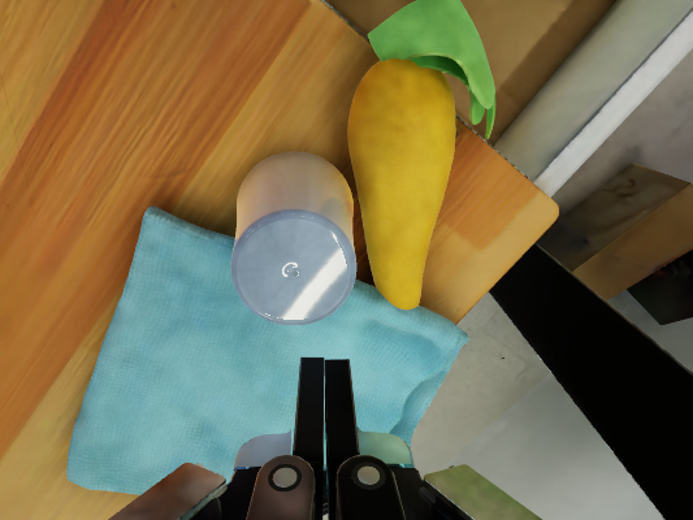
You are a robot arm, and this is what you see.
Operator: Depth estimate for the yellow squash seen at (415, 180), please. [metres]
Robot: 0.177 metres.
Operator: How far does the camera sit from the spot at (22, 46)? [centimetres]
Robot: 18.3 centimetres.
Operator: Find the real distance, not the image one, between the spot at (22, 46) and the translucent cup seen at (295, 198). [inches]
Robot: 4.8 inches.
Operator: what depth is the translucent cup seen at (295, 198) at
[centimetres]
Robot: 16.0 centimetres.
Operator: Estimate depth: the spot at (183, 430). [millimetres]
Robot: 240 millimetres.
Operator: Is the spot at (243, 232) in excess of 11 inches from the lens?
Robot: Nope.
